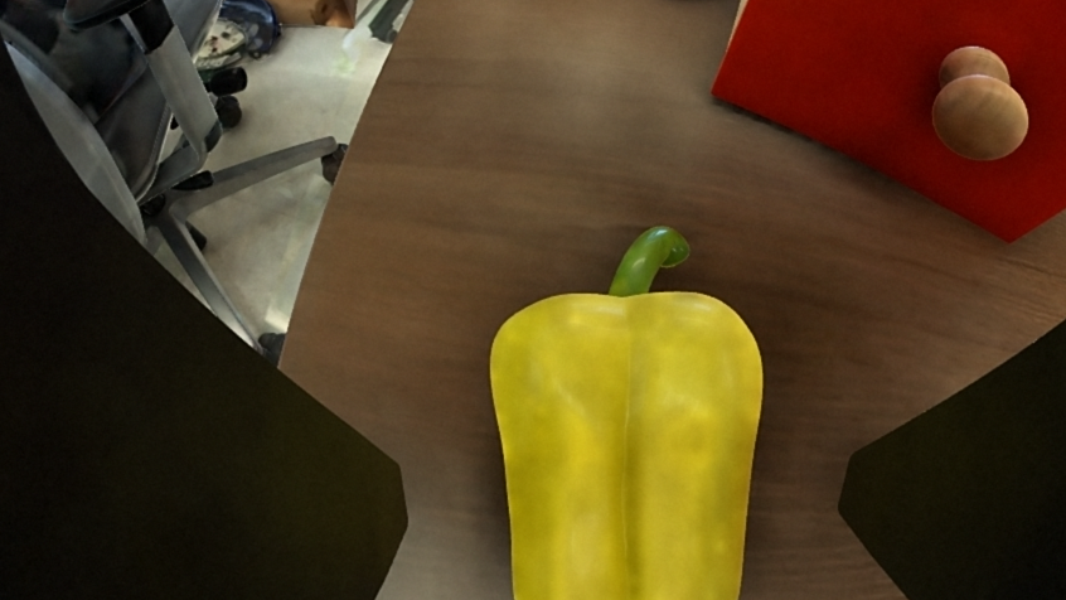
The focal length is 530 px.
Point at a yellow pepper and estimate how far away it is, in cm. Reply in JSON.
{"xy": [657, 455], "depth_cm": 7.0}
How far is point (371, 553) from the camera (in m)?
0.062
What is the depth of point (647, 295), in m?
0.080
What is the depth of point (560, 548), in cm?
6.9
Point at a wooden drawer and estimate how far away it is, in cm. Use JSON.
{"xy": [917, 39], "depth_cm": 9.1}
